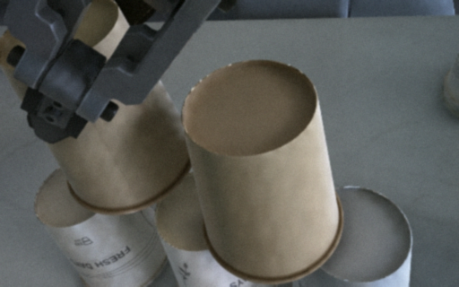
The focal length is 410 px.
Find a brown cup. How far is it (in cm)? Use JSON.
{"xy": [281, 168], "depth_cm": 14.0}
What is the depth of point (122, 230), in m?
0.254
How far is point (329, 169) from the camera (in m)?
0.171
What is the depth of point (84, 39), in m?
0.160
